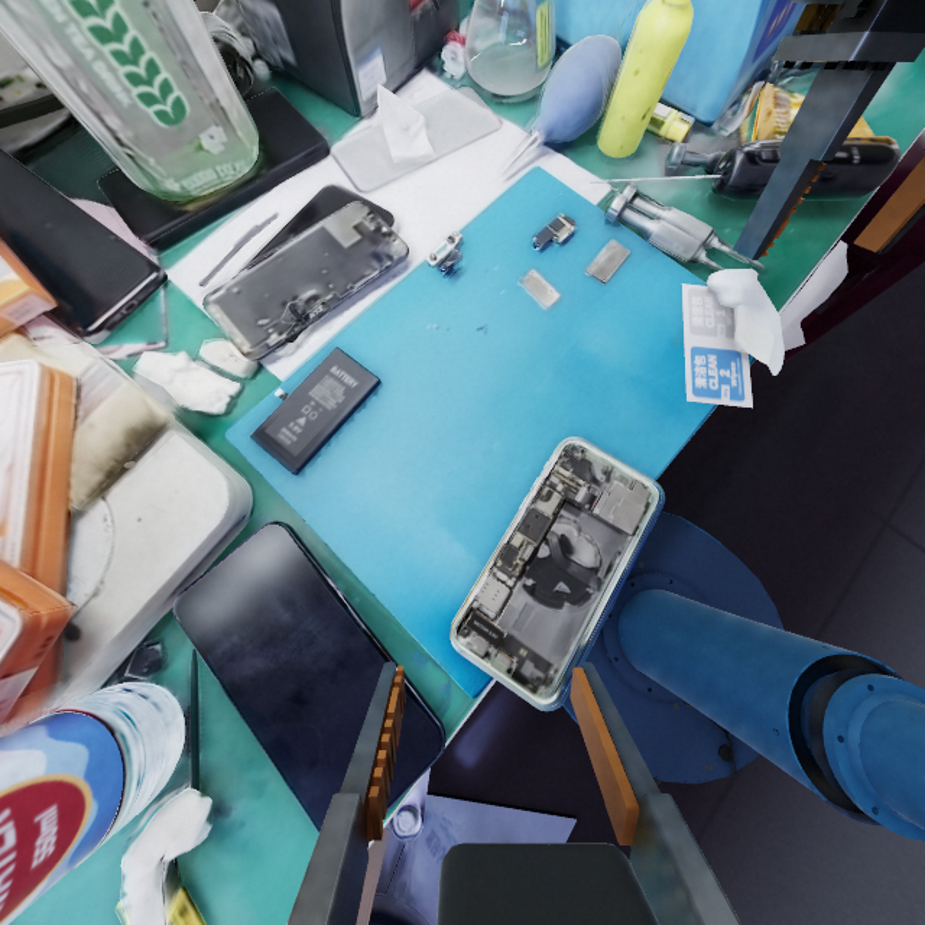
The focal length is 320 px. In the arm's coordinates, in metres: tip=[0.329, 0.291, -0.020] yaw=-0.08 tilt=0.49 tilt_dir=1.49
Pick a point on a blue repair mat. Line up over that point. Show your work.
Blue repair mat: at (464, 416)
Spot straight below the gripper: (478, 625)
Offset right in the image ≈ -0.008 m
Offset up in the image ≈ 0.129 m
Image right, in the arm's axes = (cos(yaw), sin(yaw)) = (cos(-0.08), sin(-0.08)) = (0.997, -0.080)
Image up, in the arm's axes = (-sin(yaw), cos(yaw)) = (0.080, 0.997)
Move = offset right × image right + offset up × image up = -0.008 × (0.997, -0.080) + 0.129 × (0.080, 0.997) = (0.002, 0.129) m
New position = tip + move = (0.329, 0.291) + (0.002, 0.129) = (0.331, 0.420) m
Length of the move = √(0.002² + 0.129²) = 0.129 m
Lined up already (within 0.02 m)? 0.129 ≥ 0.02, so no
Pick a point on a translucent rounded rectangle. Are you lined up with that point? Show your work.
Translucent rounded rectangle: at (461, 114)
Spot straight below the gripper: (478, 625)
Offset right in the image ≈ -0.011 m
Offset up in the image ≈ 0.408 m
Image right, in the arm's axes = (cos(yaw), sin(yaw)) = (cos(-0.08), sin(-0.08)) = (0.997, -0.080)
Image up, in the arm's axes = (-sin(yaw), cos(yaw)) = (0.080, 0.997)
Move = offset right × image right + offset up × image up = -0.011 × (0.997, -0.080) + 0.408 × (0.080, 0.997) = (0.022, 0.408) m
New position = tip + move = (0.329, 0.291) + (0.022, 0.408) = (0.351, 0.699) m
Length of the move = √(0.022² + 0.408²) = 0.409 m
Lined up (within 0.02 m)? 0.409 ≥ 0.02, so no
